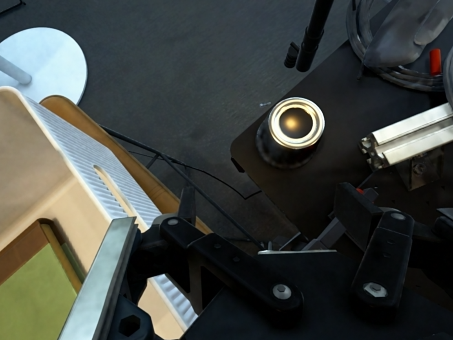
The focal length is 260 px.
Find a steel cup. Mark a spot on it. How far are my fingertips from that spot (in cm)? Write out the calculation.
Where the fingertips would meet: at (262, 189), depth: about 17.2 cm
Steel cup: at (291, 140), depth: about 26.6 cm
Ahead = object depth - fingertip depth = 26.6 - 17.2 = 9.4 cm
Right of the fingertips: about 4.6 cm
Down from the fingertips: about -4.0 cm
Distance = sqrt(ahead^2 + right^2 + down^2) = sqrt(9.4^2 + 4.6^2 + (-4.0)^2) = 11.2 cm
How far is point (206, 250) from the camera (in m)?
0.089
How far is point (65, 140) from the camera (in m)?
0.230
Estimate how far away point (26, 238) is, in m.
0.333
